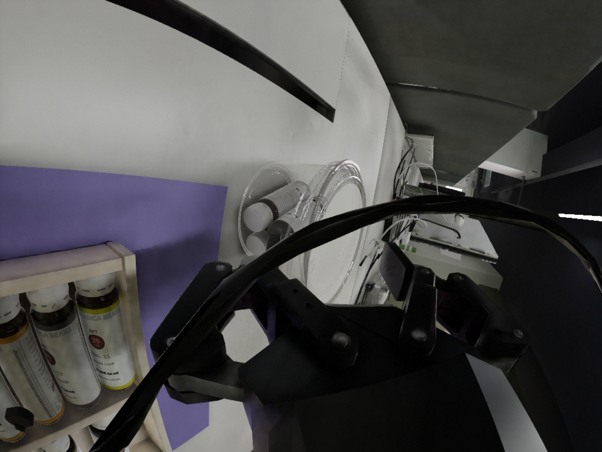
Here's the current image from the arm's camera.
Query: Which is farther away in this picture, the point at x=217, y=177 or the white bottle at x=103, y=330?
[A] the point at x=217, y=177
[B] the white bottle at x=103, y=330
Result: A
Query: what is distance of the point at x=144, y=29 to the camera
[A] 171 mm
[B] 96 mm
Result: B
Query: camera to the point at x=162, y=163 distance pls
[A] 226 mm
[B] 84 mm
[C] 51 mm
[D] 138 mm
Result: D
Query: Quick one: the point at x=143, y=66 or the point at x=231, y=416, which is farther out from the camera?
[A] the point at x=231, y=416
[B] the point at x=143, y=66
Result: A
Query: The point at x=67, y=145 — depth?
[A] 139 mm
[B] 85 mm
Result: B
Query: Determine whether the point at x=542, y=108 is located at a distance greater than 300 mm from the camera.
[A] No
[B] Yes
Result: B
